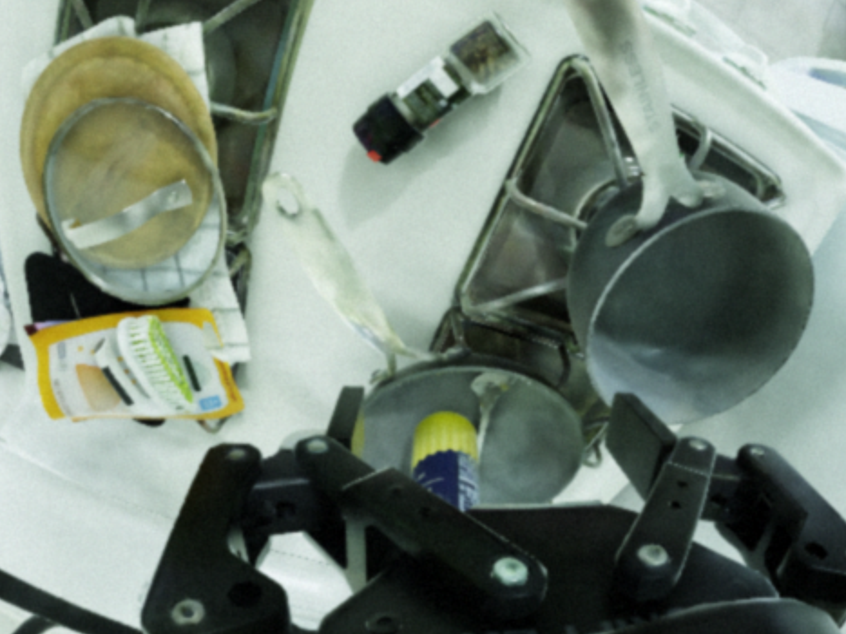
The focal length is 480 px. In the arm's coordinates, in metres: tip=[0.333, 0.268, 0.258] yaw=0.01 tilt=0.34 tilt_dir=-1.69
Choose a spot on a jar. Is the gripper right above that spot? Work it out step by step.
Jar: at (475, 53)
Where the gripper would land: (463, 195)
Error right in the picture ≈ -0.005 m, ignoring height (the point only appears right of the landing spot because of the viewpoint)
Error up in the picture ≈ 0.107 m
Picture right, in the arm's axes = (cos(yaw), sin(yaw)) = (cos(0.01), sin(0.01)) = (1.000, 0.010)
Picture up, in the arm's axes = (-sin(yaw), cos(yaw)) = (-0.010, 1.000)
Move = error right × picture right + error up × picture up = -0.005 × (1.000, 0.010) + 0.107 × (-0.010, 1.000) = (-0.006, 0.107) m
Goal = tip + move = (0.333, 0.268) + (-0.006, 0.107) = (0.327, 0.375) m
Distance to move = √((-0.006)² + 0.107²) = 0.107 m
Lined up (within 0.02 m)? 0.107 ≥ 0.02, so no
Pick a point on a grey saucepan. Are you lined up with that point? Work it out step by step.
Grey saucepan: at (678, 301)
Where the gripper would land: (463, 195)
Error right in the picture ≈ 0.175 m
Error up in the picture ≈ -0.050 m
Picture right, in the arm's axes = (cos(yaw), sin(yaw)) = (cos(0.01), sin(0.01)) = (1.000, 0.010)
Picture up, in the arm's axes = (-sin(yaw), cos(yaw)) = (-0.010, 1.000)
Move = error right × picture right + error up × picture up = 0.175 × (1.000, 0.010) + (-0.050) × (-0.010, 1.000) = (0.175, -0.048) m
Goal = tip + move = (0.333, 0.268) + (0.175, -0.048) = (0.508, 0.220) m
Distance to move = √(0.175² + (-0.048)²) = 0.181 m
Lined up (within 0.02 m)? 0.181 ≥ 0.02, so no
